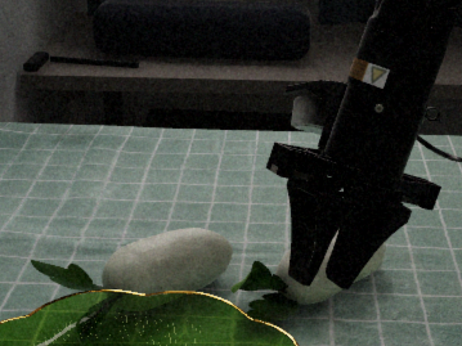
1. Tell me how wide the dark case is.
0.10 m
2. Which sits closer to the camera, the white radish at <152, 269> or the black rod, in this frame?
the white radish
3. Tell me how far into the scene the dark case sits, measured from the camera.
1.60 m
